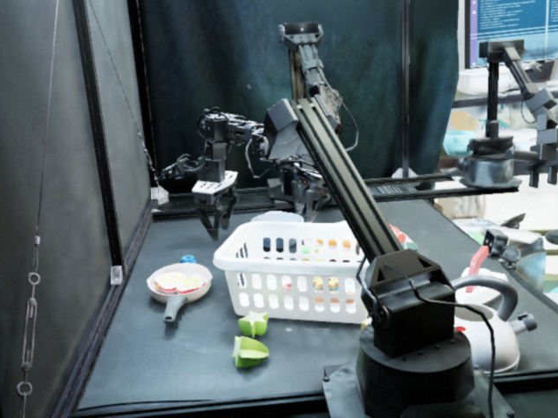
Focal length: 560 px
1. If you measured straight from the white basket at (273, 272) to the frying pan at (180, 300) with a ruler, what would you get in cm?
approx 19.4 cm
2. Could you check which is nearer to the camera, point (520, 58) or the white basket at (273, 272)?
It's the white basket at (273, 272).
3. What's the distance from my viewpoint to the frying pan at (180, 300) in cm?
Roughly 96.3 cm.
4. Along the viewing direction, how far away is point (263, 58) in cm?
Around 165.9 cm.
